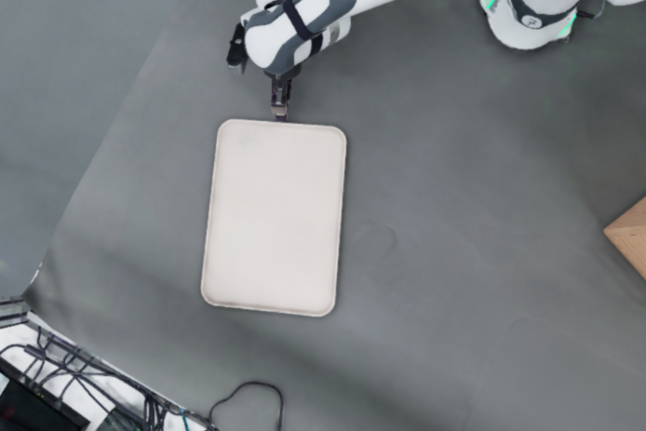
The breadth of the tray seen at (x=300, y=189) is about 0.27 m.
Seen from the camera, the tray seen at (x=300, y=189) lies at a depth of 1.25 m.
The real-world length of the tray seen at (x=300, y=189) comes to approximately 0.38 m.
